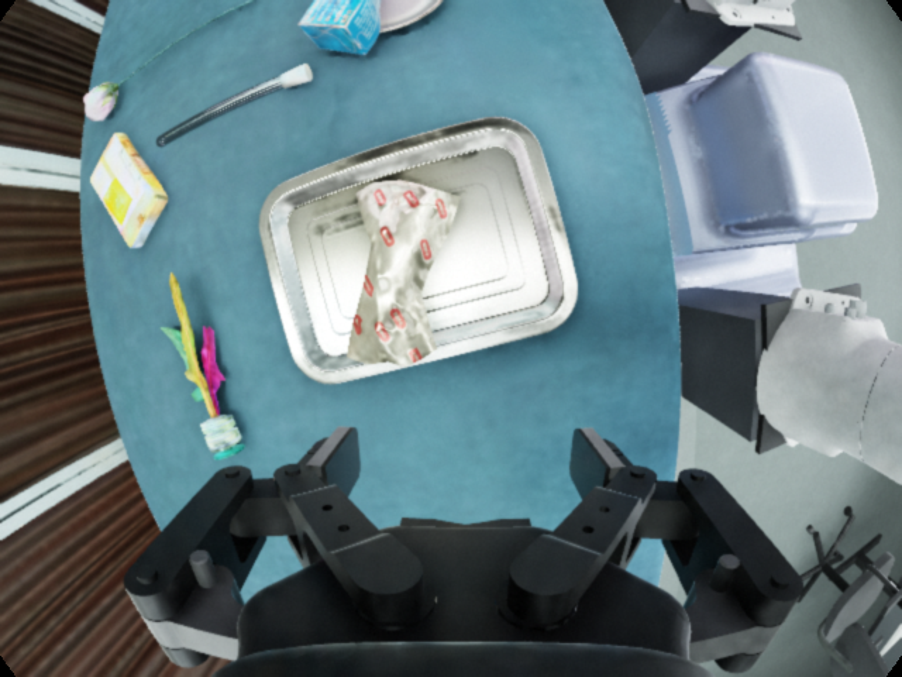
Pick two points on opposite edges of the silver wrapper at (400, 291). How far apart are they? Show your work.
Physical span ≈ 14.2 cm
Edge pixels: (395, 363), (409, 182)
Span in pixels = sqrt((409 - 395)^2 + (363 - 182)^2) = 182 px
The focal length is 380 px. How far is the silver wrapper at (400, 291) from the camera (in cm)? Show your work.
Distance from the camera = focal length * physical span / span in pixels = 380 * 14.2 / 182 = 29.6 cm
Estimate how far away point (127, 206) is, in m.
0.29
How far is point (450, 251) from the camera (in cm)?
30.7
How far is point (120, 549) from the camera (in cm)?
36.8
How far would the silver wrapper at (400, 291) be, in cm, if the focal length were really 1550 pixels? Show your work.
Distance from the camera = focal length * physical span / span in pixels = 1550 * 14.2 / 182 = 120.9 cm
